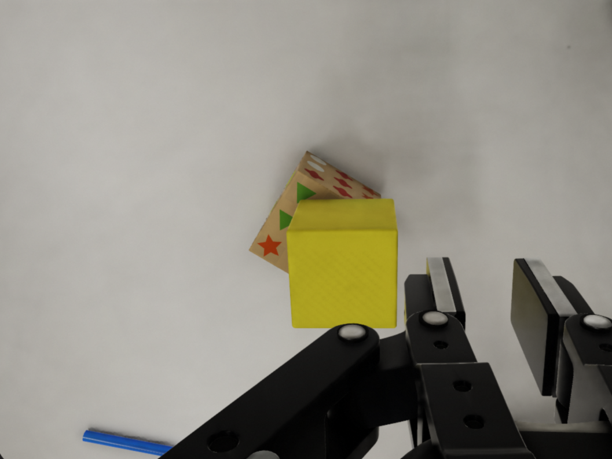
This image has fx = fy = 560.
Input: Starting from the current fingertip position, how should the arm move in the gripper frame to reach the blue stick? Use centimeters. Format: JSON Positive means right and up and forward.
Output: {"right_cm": -21.6, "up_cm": -21.1, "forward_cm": 17.1}
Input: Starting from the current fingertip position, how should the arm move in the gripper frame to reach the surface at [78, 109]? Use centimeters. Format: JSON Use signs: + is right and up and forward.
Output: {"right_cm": -21.2, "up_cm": 2.8, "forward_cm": 17.8}
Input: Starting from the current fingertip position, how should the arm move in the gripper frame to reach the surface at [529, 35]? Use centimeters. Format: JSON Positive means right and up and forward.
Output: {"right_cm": 5.1, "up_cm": 7.1, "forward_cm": 18.3}
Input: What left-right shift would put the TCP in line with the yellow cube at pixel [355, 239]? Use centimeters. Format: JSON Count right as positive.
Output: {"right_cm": -4.0}
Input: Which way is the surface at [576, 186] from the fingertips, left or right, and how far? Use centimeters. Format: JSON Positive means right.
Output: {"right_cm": 8.9}
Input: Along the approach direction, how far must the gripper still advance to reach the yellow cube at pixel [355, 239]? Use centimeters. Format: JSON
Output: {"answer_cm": 7.7}
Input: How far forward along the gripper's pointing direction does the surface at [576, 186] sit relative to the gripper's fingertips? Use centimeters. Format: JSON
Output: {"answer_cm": 18.3}
